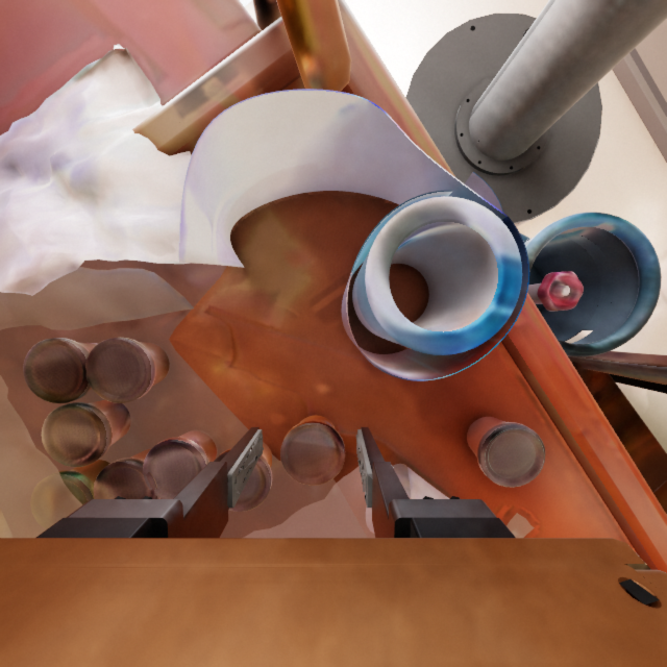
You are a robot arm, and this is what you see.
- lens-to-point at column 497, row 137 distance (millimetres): 553
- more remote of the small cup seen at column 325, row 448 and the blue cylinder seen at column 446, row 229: small cup
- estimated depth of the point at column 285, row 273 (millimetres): 161
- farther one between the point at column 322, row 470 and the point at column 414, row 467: point at column 414, row 467
